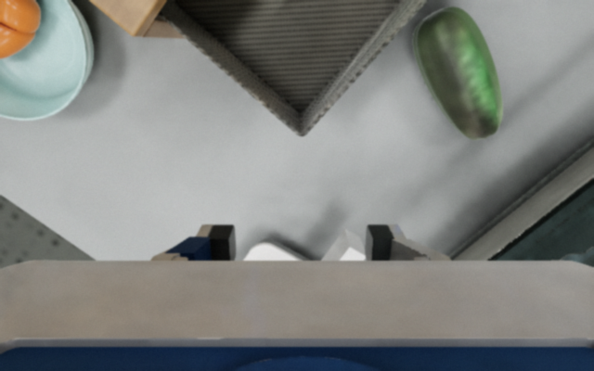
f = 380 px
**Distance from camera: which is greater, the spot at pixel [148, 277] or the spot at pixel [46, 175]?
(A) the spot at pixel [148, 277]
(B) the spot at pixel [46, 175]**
(B) the spot at pixel [46, 175]

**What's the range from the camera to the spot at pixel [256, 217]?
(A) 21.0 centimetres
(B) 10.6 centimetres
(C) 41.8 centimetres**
(C) 41.8 centimetres

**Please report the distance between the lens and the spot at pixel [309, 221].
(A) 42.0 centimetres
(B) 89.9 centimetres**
(A) 42.0 centimetres

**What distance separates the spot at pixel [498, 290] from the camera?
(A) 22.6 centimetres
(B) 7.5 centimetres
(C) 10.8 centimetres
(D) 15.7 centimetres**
(C) 10.8 centimetres

